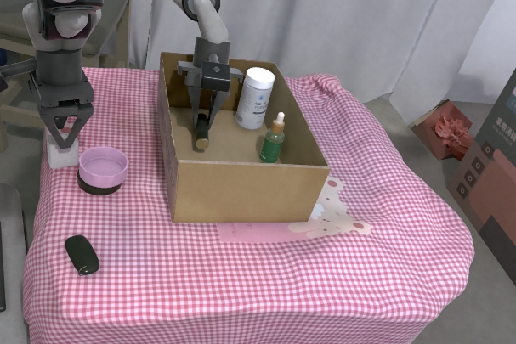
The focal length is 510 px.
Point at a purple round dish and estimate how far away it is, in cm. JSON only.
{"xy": [95, 165], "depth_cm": 73.1}
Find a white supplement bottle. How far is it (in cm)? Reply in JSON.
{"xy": [254, 116], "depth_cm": 88.4}
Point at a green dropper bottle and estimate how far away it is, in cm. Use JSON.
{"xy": [268, 153], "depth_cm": 81.8}
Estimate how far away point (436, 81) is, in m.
1.85
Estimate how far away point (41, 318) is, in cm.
60.2
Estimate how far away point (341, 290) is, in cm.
64.6
